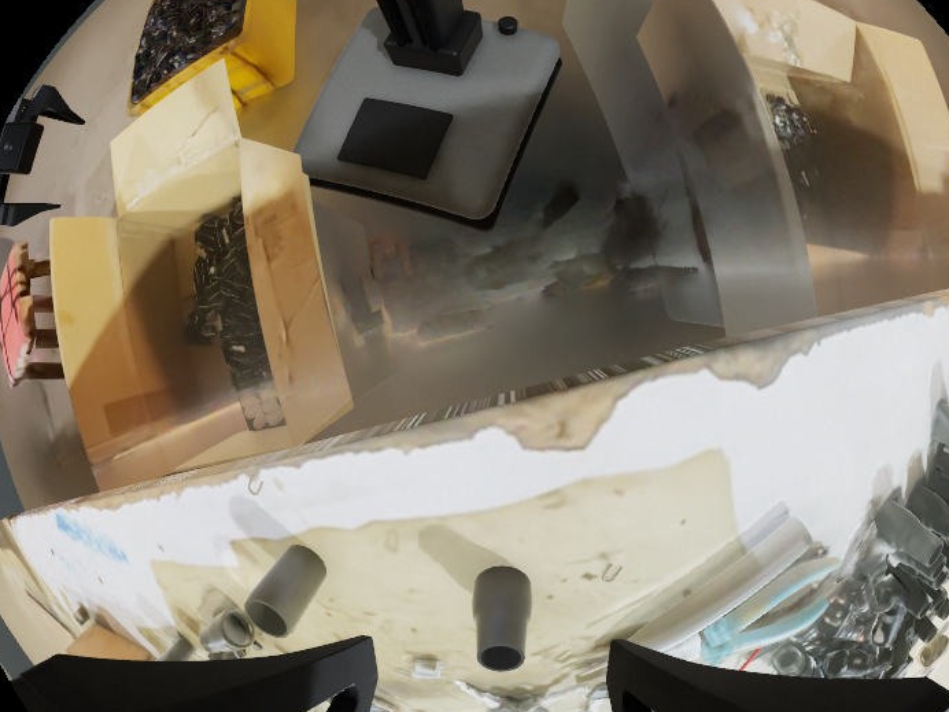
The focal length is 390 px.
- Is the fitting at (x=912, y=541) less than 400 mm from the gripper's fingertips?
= yes
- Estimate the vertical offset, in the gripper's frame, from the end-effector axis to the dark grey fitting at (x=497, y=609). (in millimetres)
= 13 down
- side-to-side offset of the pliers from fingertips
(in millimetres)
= 118 right
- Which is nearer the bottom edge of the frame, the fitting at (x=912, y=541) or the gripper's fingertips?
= the gripper's fingertips
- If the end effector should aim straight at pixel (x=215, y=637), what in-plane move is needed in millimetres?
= 164 left, 69 down
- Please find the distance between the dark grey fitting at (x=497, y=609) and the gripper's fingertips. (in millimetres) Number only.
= 56
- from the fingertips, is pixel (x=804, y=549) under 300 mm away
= yes
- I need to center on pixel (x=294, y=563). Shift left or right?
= left
